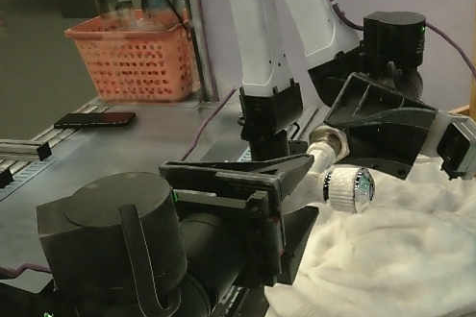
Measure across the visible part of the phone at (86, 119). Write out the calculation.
Real span ≈ 16.7 cm
Edge pixels: (56, 121), (133, 118)
Span in the image = √((133 - 56)² + (121 - 118)²) = 77 px
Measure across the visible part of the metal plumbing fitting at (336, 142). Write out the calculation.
Real span ≈ 4.1 cm
Edge pixels: (316, 126), (349, 152)
Span in the image = √((349 - 316)² + (152 - 126)²) = 42 px
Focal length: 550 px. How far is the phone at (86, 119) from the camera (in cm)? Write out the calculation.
Distance = focal length · real span / span in the image = 550 · 16.7 / 77 = 119.3 cm
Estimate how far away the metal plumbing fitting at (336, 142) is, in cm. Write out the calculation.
Distance = focal length · real span / span in the image = 550 · 4.1 / 42 = 53.7 cm
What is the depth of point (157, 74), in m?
1.222
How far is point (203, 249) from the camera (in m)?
0.364
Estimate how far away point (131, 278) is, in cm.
29.0
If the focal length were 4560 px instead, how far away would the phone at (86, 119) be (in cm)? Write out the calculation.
Distance = focal length · real span / span in the image = 4560 · 16.7 / 77 = 989.0 cm
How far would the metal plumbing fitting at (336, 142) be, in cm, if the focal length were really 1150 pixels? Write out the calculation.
Distance = focal length · real span / span in the image = 1150 · 4.1 / 42 = 112.3 cm
